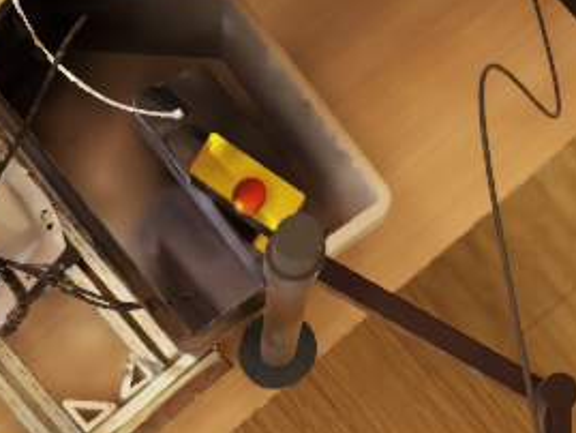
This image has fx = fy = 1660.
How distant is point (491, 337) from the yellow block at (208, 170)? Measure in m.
approximately 1.02 m
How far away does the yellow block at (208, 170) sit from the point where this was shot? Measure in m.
approximately 1.54 m
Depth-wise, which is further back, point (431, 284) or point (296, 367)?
point (431, 284)
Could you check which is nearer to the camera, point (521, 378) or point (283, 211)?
point (521, 378)
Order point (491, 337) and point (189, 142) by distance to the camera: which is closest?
point (189, 142)
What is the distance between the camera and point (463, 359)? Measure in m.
approximately 1.23 m
